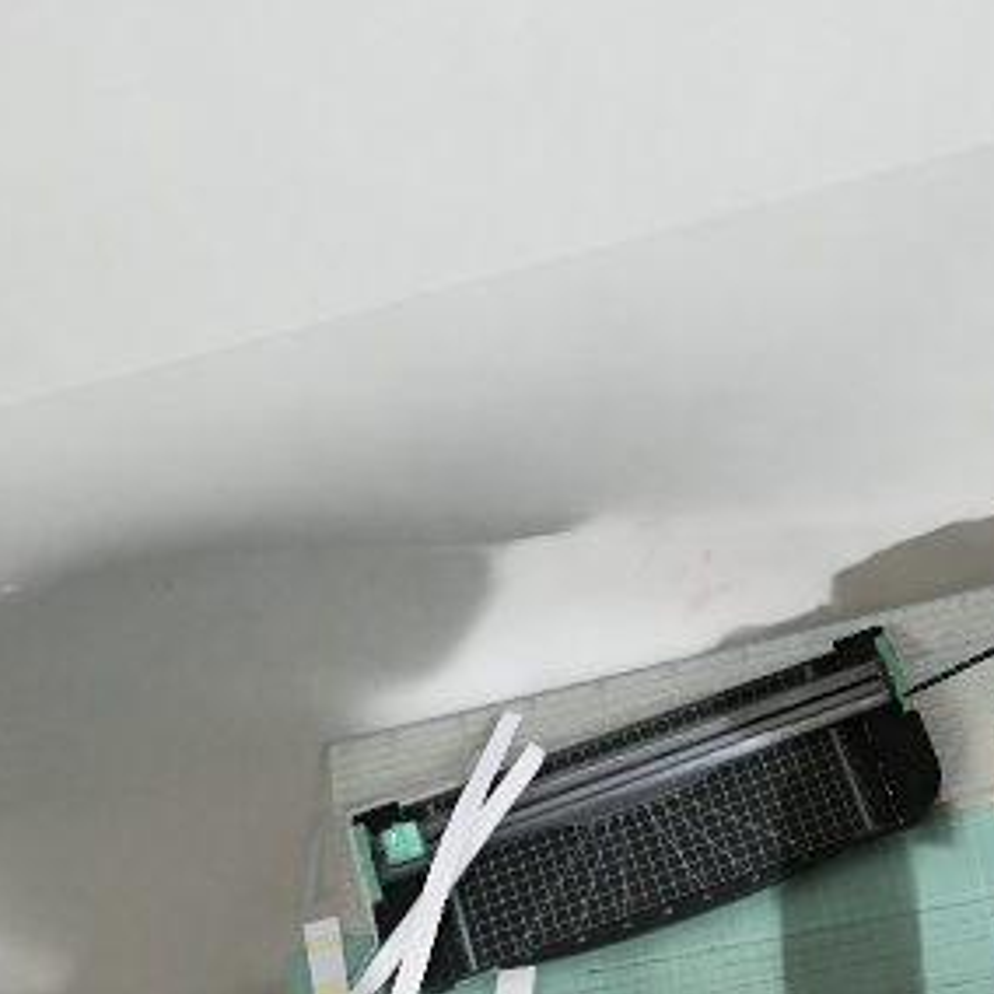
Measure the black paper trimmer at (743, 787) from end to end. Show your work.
True span ≈ 33.3 cm
Edge pixels: (445, 905), (919, 718)
Span in pixels = √((919 − 445)² + (905 − 718)²) = 510 px
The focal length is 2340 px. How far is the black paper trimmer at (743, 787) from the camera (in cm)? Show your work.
Depth = focal length × true span ÷ span in pixels = 2340 × 33.3 ÷ 510 = 152.8 cm
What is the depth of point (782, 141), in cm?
120.9
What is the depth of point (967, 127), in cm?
121.6
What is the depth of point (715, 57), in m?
1.156
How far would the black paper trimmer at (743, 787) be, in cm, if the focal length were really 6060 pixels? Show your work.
Depth = focal length × true span ÷ span in pixels = 6060 × 33.3 ÷ 510 = 395.7 cm
